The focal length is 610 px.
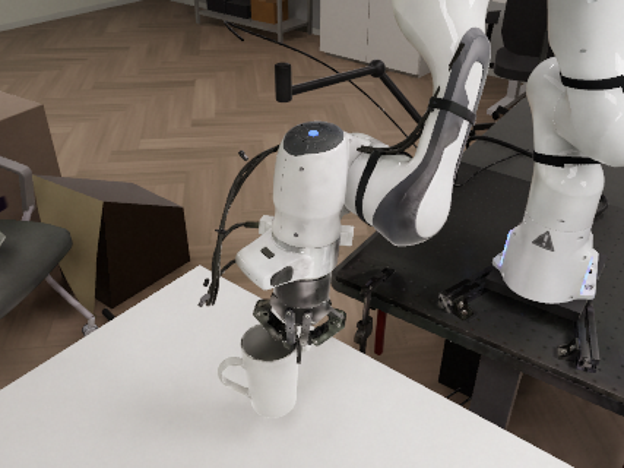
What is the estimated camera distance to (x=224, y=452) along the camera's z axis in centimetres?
93.7

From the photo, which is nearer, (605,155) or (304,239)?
(304,239)

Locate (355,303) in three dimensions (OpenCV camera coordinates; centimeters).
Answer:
(17.0, 26.9, 235.1)

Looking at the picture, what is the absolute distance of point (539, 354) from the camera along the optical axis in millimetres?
1011

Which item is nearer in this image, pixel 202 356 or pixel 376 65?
pixel 202 356

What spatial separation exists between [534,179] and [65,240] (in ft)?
4.920

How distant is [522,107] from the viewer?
193.5 cm

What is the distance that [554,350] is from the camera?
1.019 m

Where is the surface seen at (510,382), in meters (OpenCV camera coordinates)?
(0.375, 0.280, 1.136)

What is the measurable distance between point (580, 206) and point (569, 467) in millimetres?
400

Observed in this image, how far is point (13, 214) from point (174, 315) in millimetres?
1474

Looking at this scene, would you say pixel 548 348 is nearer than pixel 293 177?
No

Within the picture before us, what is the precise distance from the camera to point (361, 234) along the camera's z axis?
9.020ft

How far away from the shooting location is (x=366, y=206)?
2.375 feet

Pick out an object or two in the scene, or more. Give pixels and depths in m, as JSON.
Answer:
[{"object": "white cup", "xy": [276, 366], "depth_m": 0.850}, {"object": "carton", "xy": [123, 225], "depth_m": 2.182}, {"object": "gray chair", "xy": [10, 281], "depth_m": 1.765}]

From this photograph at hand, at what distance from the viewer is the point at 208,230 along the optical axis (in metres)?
2.773

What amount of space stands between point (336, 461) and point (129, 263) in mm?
1563

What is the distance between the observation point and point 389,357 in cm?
211.0
